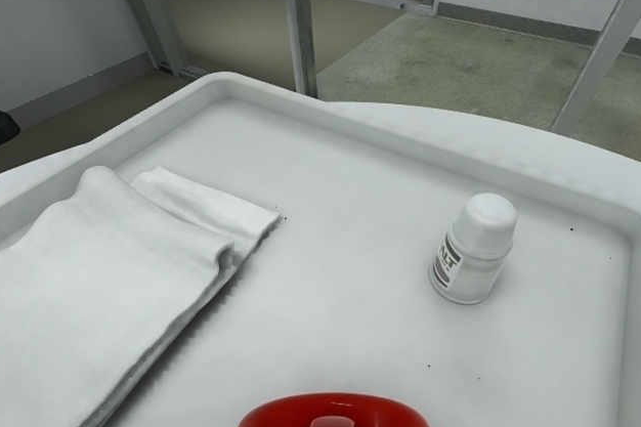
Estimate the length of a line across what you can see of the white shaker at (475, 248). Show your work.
Actual size ≈ 3.7 cm
Opposite edges: (445, 234), (503, 262)
Apparent size = √((503 − 445)² + (262 − 234)²) = 64 px
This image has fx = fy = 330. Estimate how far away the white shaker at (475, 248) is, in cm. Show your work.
Distance from the camera = focal length × actual size ÷ apparent size = 330 × 3.7 ÷ 64 = 19.1 cm
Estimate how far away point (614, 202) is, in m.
0.249
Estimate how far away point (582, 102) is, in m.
0.971
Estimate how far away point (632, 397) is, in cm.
17.5
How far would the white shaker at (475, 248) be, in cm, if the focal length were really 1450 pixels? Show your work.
Distance from the camera = focal length × actual size ÷ apparent size = 1450 × 3.7 ÷ 64 = 83.8 cm
